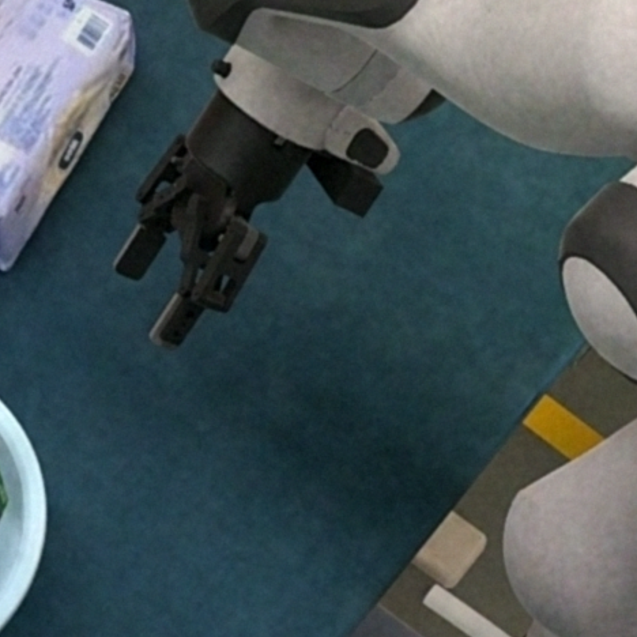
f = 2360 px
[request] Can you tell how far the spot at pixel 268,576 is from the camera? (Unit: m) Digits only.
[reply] 1.72
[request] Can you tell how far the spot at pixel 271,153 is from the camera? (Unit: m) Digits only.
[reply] 1.52
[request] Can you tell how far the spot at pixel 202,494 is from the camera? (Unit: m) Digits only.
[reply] 1.74
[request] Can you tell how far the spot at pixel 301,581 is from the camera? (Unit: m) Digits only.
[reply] 1.72
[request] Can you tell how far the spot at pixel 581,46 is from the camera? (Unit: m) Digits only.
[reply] 1.11
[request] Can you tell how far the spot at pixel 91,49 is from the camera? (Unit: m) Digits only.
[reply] 1.82
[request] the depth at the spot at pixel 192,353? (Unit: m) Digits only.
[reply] 1.79
